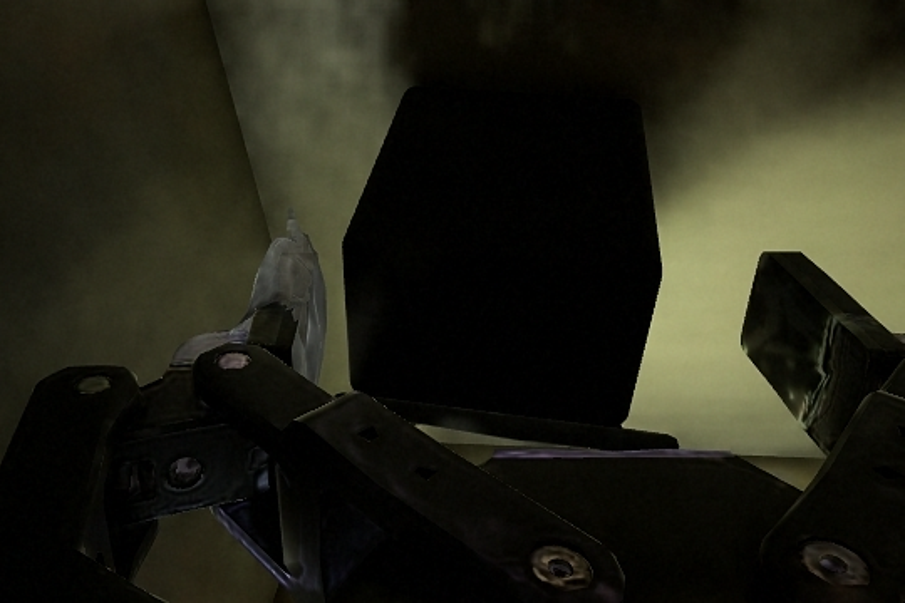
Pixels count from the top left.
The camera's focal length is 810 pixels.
Do I correct left or right to get aligned with the spot at pixel (x=766, y=30)?
right
TCP to the spot at pixel (x=827, y=139), side/vertical/depth components in millimeters?
right 81, up 17, forward 42
What advance is still needed to bring the fingertips level with the spot at pixel (x=572, y=128) in millimeters? Leave out the unit.
31
